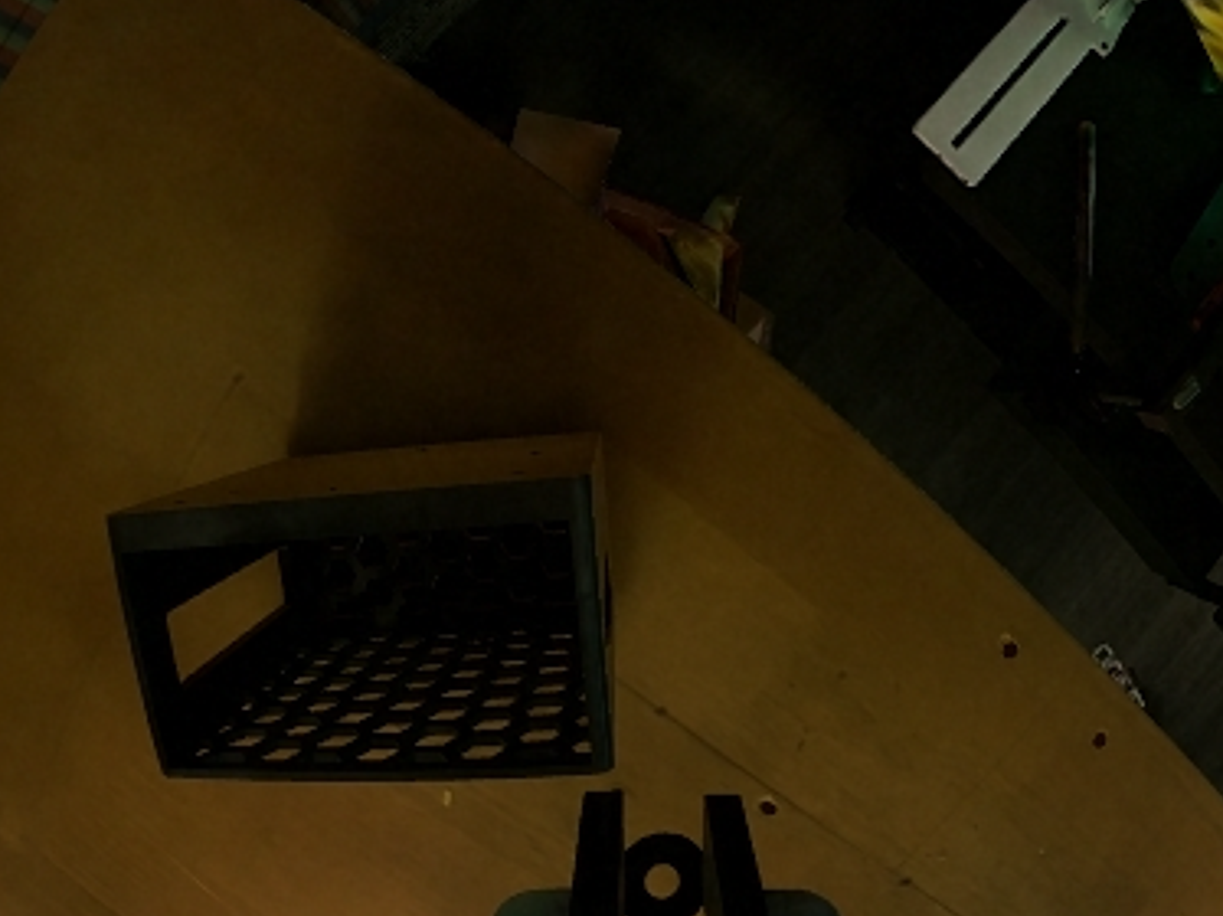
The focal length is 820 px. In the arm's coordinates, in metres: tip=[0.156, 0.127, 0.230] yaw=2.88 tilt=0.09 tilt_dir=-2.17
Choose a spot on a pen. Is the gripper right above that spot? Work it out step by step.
Pen: pixel (1090, 152)
Spot straight below the gripper: (637, 576)
Gap right in the image ≈ 0.227 m
Gap up in the image ≈ 0.203 m
Image right, in the arm's axes = (cos(yaw), sin(yaw)) = (cos(2.88), sin(2.88)) = (-0.966, 0.259)
Image up, in the arm's axes = (-sin(yaw), cos(yaw)) = (-0.259, -0.966)
Move = gap right · image right + gap up · image up = 0.227 · (-0.966, 0.259) + 0.203 · (-0.259, -0.966) = (-0.272, -0.137) m
Target = tip + move = (0.156, 0.127) + (-0.272, -0.137) = (-0.116, -0.010) m
Distance to move = √((-0.272)² + (-0.137)²) = 0.305 m
Lined up (within 0.02 m)? 0.305 ≥ 0.02, so no
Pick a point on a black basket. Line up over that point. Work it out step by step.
Black basket: pixel (537, 485)
Spot straight below the gripper: (637, 576)
Gap right in the image ≈ -0.027 m
Gap up in the image ≈ 0.057 m
Image right, in the arm's axes = (cos(yaw), sin(yaw)) = (cos(2.88), sin(2.88)) = (-0.966, 0.259)
Image up, in the arm's axes = (-sin(yaw), cos(yaw)) = (-0.259, -0.966)
Move = gap right · image right + gap up · image up = -0.027 · (-0.966, 0.259) + 0.057 · (-0.259, -0.966) = (0.011, -0.062) m
Target = tip + move = (0.156, 0.127) + (0.011, -0.062) = (0.167, 0.065) m
Distance to move = √(0.011² + (-0.062)²) = 0.063 m
Lined up before moving (within 0.02 m)? 0.063 ≥ 0.02, so no
